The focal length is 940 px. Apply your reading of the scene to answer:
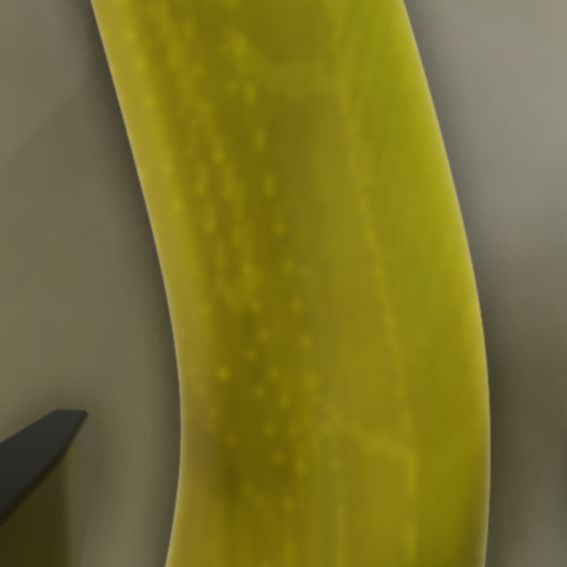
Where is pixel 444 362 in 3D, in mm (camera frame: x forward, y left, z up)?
(98, -16, -8)

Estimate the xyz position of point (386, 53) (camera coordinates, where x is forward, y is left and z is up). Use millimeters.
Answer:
(94, -10, 23)

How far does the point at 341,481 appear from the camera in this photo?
0.315 ft

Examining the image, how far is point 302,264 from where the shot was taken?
93 millimetres

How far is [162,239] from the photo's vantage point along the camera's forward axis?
105 millimetres

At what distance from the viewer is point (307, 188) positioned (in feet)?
0.302

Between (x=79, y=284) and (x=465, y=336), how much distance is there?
0.056 metres

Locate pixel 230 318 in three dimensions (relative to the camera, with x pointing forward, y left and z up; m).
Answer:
(0.096, 0.005, -0.003)

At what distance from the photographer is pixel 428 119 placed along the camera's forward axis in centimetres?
9.8

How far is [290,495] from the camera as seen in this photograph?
0.096 metres

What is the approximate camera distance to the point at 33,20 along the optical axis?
0.125m

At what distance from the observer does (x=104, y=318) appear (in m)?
0.131

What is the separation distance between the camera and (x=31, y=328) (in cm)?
13.1

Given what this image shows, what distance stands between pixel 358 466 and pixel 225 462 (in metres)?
0.014
